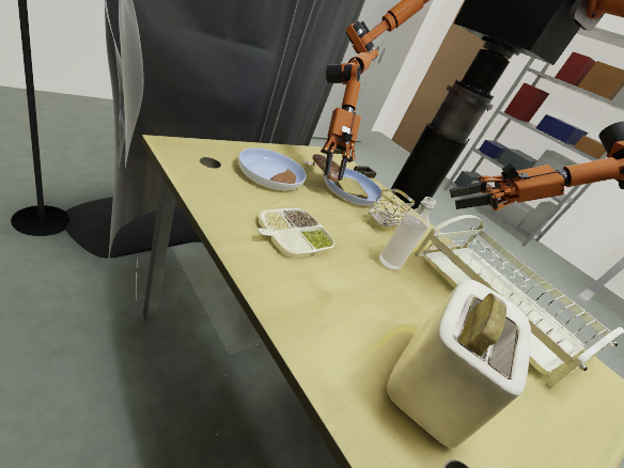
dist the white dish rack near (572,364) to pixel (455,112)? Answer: 80.5 centimeters
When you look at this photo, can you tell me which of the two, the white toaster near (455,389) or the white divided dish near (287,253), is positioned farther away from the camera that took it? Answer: the white divided dish
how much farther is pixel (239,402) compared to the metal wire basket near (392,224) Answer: 16.9 centimeters
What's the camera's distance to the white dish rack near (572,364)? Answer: 70.1 centimeters
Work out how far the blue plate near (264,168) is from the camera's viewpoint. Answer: 107.2 centimeters
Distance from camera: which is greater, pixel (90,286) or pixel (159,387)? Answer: pixel (90,286)
